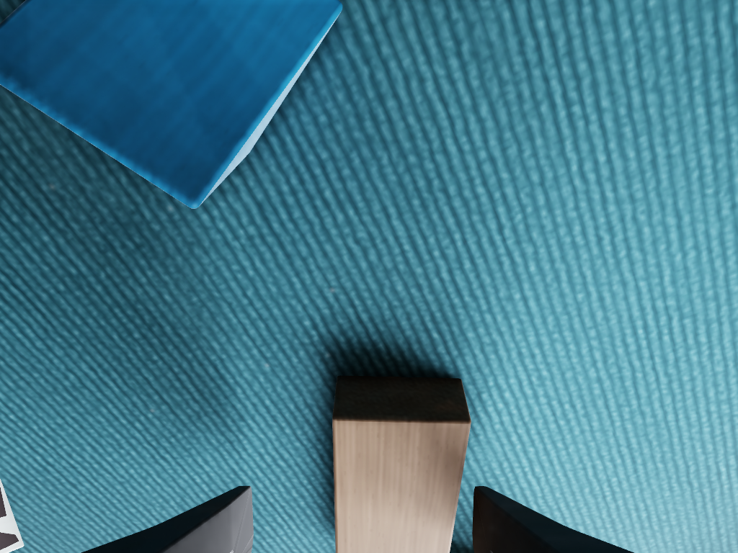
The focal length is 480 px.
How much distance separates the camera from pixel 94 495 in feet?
0.41

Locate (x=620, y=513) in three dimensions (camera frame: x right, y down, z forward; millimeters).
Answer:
(66, 62, 125)

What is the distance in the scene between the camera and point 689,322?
9.6cm

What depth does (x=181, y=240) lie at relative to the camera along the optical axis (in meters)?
0.09

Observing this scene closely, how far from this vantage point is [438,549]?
0.11m

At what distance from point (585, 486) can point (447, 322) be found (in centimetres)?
6.2

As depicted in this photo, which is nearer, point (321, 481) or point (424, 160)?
point (424, 160)

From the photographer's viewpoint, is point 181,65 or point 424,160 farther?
point 424,160

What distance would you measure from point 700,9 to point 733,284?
0.05 meters

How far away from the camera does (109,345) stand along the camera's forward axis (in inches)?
3.99

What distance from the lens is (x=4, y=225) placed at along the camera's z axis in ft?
0.29

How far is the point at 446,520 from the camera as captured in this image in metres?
0.11

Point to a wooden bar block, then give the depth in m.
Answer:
[383, 445], 0.096 m

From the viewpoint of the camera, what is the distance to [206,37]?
0.06 meters

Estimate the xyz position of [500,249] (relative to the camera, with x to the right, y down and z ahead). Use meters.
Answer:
(0.025, -0.005, 0.089)

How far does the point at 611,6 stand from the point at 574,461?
0.10 m

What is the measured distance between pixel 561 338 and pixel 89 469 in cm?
11.7

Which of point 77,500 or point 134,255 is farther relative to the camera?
point 77,500
